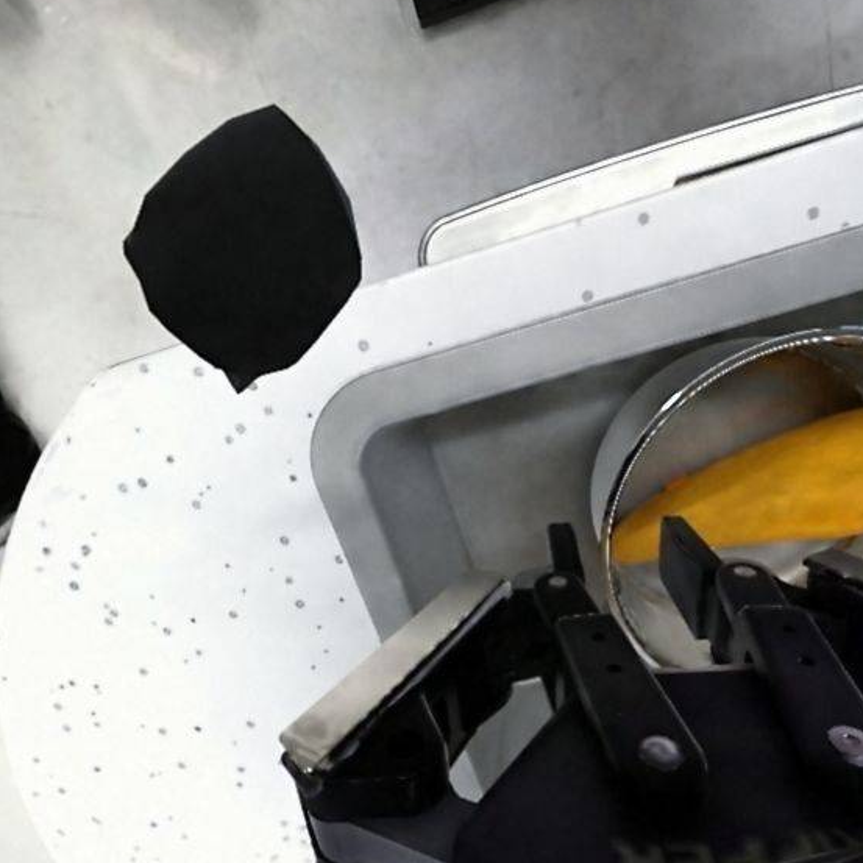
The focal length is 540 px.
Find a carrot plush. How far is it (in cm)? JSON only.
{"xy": [821, 492], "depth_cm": 18.3}
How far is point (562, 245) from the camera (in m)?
0.137
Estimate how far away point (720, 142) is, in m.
0.239
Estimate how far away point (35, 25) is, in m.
0.585
